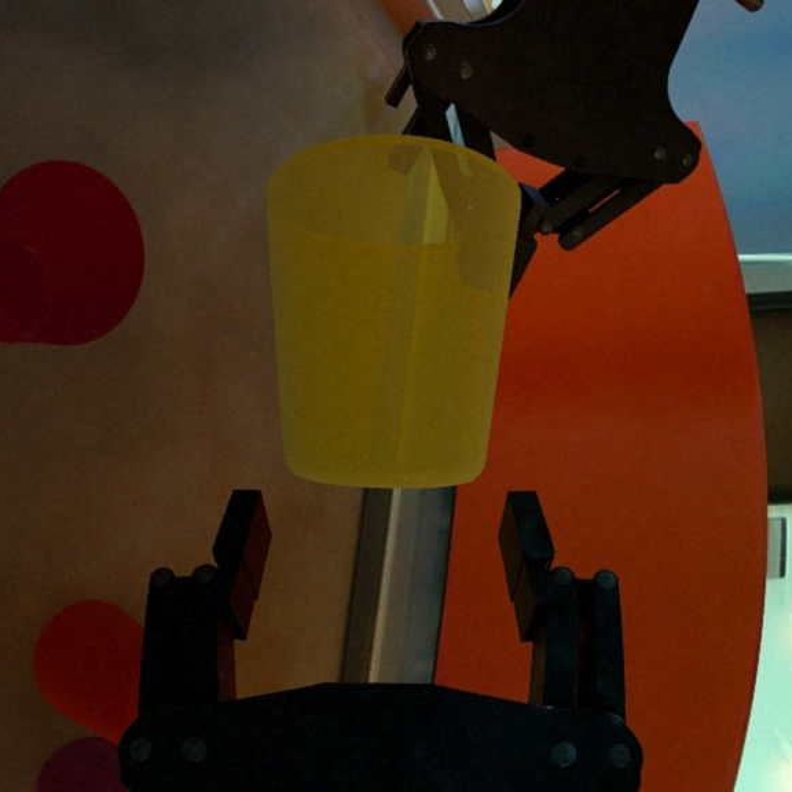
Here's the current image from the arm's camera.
Verify: TCP axis passes within 4 cm of the spot at (439, 46). (yes/no)

no

Tell me if the tool tip is pointed at the yellow cup located at (407, 297) with no more than 3 cm of miss. (yes/no)

no

How far is the crimson cup located at (46, 244) from where the fingertips are? Answer in centimeters. Number only.

22.5

whats the distance gripper tips -> the spot at (586, 117)
Answer in centimeters. Number only.

11.7

How far are you from the spot at (531, 245)? Measure from the fingertips. Answer in centimeters. Number only.

9.0

